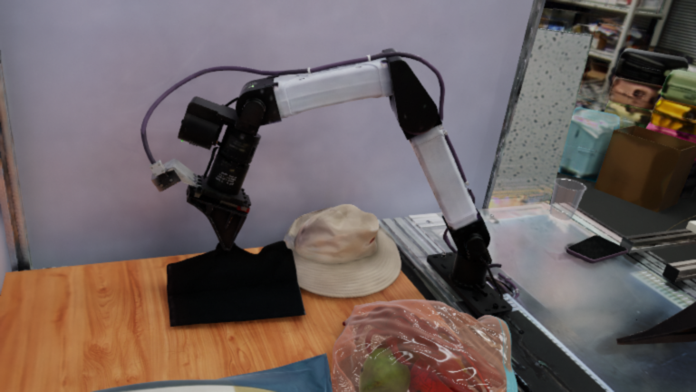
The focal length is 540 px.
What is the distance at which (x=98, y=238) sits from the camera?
3.455ft

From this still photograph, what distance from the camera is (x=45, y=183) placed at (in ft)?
3.192

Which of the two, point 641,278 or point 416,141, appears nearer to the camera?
point 416,141

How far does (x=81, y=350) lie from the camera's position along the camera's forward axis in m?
0.796

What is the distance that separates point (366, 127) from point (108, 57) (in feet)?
1.710

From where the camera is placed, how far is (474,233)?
954 mm

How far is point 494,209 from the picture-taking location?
1420mm

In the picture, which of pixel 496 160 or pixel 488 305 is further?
pixel 496 160

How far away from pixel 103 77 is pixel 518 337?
84.6 cm

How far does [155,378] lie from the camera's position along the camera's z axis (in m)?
0.764

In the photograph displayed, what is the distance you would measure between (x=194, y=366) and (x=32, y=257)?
452 millimetres

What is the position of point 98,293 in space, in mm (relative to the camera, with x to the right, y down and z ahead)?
(-423, 165, 921)

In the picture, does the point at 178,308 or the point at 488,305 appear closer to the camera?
the point at 178,308

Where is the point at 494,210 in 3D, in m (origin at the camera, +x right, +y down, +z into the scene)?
(0.381, 0.037, 1.415)

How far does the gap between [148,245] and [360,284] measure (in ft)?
1.448

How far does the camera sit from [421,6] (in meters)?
1.104

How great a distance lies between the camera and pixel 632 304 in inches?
42.44
